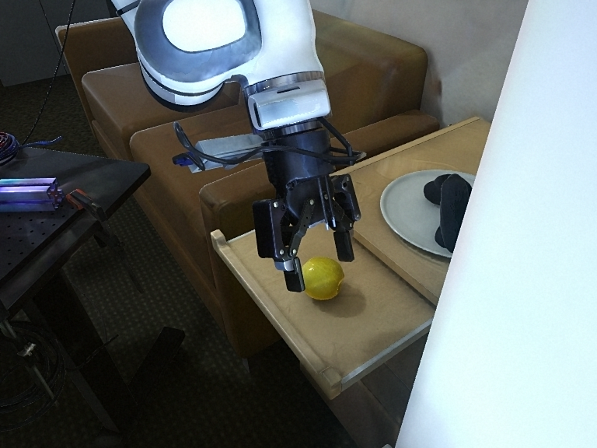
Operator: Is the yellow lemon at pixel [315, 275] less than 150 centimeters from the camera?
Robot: Yes
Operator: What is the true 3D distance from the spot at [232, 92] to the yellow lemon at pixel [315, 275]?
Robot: Roughly 131.9 centimeters
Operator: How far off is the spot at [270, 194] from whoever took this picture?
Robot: Roughly 93.1 centimeters
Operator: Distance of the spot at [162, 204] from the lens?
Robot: Roughly 143.0 centimeters
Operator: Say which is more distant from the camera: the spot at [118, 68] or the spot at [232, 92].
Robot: The spot at [118, 68]
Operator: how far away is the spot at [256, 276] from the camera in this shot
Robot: Roughly 71.8 centimeters
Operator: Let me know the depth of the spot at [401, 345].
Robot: Roughly 61.4 centimeters
